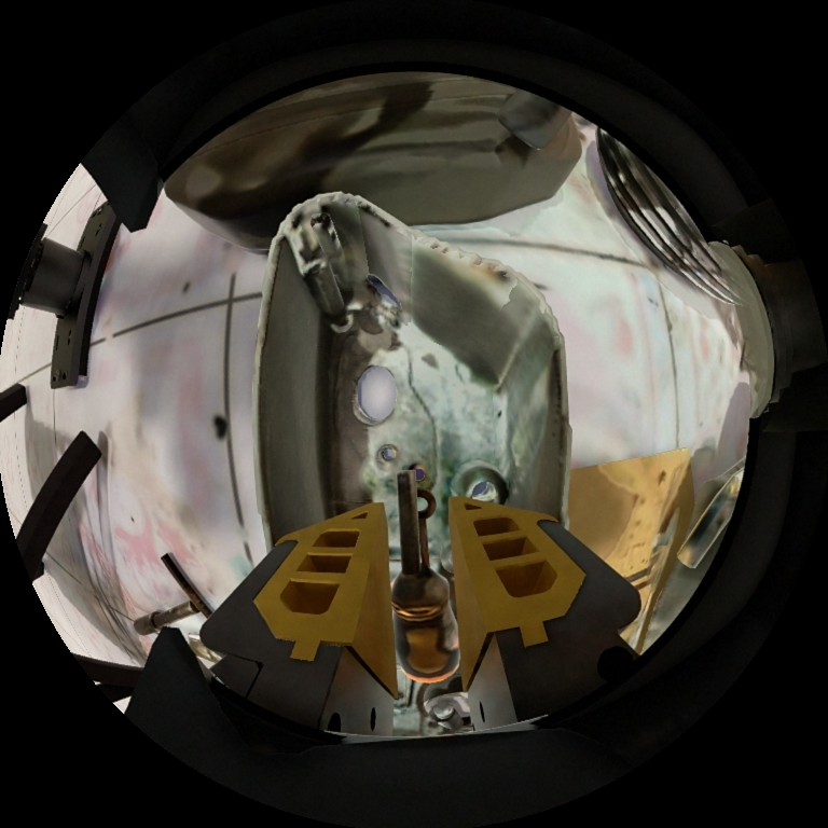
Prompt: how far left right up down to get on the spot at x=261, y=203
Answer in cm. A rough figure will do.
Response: I'd say 7 centimeters to the left and 11 centimeters up.

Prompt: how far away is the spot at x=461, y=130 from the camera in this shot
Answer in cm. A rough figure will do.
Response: I'd estimate 8 centimeters.

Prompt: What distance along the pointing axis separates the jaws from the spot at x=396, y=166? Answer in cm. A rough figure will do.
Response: 5 centimeters from the fingertips.

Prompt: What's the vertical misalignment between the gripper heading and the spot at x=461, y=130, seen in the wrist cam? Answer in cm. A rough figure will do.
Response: Nudge it 14 centimeters up.

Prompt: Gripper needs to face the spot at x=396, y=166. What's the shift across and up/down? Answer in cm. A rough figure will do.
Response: Shift 1 centimeter to the left and 12 centimeters up.

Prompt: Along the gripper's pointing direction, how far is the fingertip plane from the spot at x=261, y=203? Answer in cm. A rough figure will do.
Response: About 5 centimeters along the axis.

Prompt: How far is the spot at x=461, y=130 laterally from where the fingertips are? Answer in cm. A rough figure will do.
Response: My estimate is 2 centimeters to the right.

